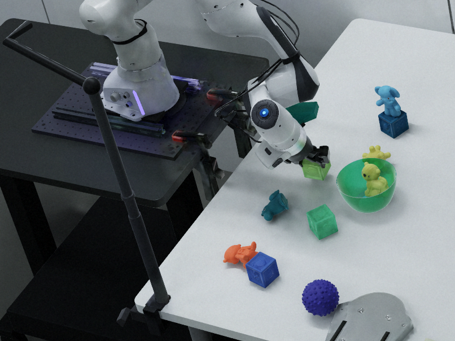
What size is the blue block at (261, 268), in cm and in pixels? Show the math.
Actual span ≈ 7.4 cm
Opposite edges: (251, 258), (273, 280)
Span in the image = √((273 − 251)² + (280 − 258)²) = 31 px
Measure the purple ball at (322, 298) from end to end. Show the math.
Actual span ≈ 8.5 cm
Opposite edges: (304, 288), (336, 306)
Span in the image = √((336 − 304)² + (306 − 288)²) = 37 px
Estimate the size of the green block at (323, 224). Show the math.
Actual span ≈ 7.6 cm
Opposite edges: (315, 207), (328, 235)
Span in the image = √((328 − 315)² + (235 − 207)²) = 31 px
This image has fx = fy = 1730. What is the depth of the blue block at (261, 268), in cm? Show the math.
Depth = focal length × actual span ÷ span in the image = 1730 × 7.4 ÷ 31 = 413.0 cm
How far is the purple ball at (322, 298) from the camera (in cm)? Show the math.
Depth = focal length × actual span ÷ span in the image = 1730 × 8.5 ÷ 37 = 397.4 cm
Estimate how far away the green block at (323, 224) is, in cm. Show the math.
Depth = focal length × actual span ÷ span in the image = 1730 × 7.6 ÷ 31 = 424.1 cm
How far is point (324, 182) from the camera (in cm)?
440.9
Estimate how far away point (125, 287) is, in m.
5.04
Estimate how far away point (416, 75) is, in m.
4.69
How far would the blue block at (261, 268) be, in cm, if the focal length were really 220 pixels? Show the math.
Depth = focal length × actual span ÷ span in the image = 220 × 7.4 ÷ 31 = 52.5 cm
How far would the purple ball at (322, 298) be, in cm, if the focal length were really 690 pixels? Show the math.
Depth = focal length × actual span ÷ span in the image = 690 × 8.5 ÷ 37 = 158.5 cm
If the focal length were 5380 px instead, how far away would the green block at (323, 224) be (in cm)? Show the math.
Depth = focal length × actual span ÷ span in the image = 5380 × 7.6 ÷ 31 = 1319.0 cm
